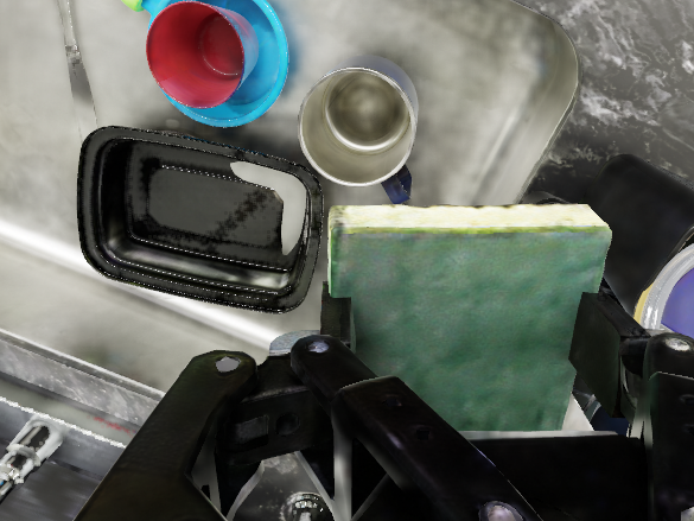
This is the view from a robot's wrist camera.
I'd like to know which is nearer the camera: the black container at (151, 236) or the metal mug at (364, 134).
the metal mug

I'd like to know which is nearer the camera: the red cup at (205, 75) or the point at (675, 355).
the point at (675, 355)

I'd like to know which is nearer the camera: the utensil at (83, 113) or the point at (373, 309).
the point at (373, 309)

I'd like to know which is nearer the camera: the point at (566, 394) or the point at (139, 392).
the point at (566, 394)

